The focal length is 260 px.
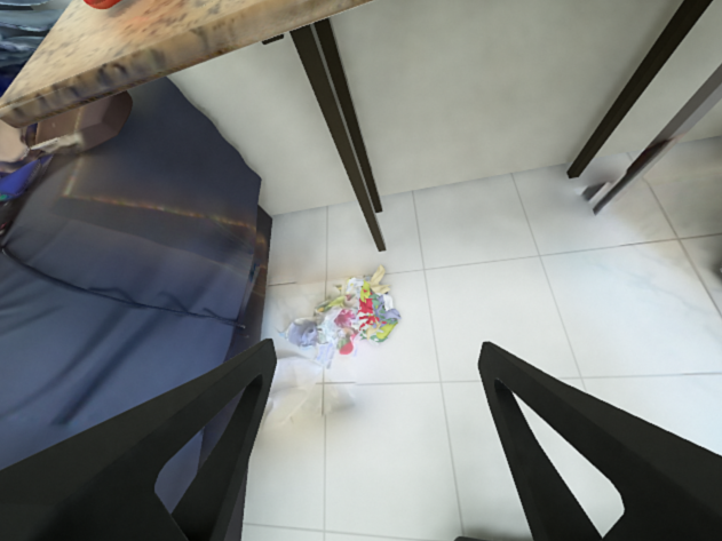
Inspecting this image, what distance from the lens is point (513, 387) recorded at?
3.33 inches

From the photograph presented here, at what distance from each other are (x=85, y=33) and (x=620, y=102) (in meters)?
1.040

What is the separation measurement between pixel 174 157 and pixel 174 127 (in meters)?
0.086

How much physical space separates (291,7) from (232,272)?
26.02 inches

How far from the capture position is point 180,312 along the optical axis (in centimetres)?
56.7

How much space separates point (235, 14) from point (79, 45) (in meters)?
0.190

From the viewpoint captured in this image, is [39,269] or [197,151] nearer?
[39,269]

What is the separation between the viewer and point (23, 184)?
39.6 cm

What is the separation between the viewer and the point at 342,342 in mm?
868

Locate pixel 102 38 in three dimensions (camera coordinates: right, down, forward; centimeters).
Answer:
(-24.1, -21.6, 24.2)

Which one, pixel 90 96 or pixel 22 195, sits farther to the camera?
pixel 22 195

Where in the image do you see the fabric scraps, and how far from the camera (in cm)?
[342, 311], 92.1 cm

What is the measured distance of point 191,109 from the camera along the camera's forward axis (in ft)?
2.178

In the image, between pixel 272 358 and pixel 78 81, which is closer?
pixel 272 358

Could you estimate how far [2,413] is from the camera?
34.1cm

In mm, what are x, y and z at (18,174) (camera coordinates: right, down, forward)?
(-524, -147, 397)

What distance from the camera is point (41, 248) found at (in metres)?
0.390

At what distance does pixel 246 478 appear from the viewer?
0.791 meters
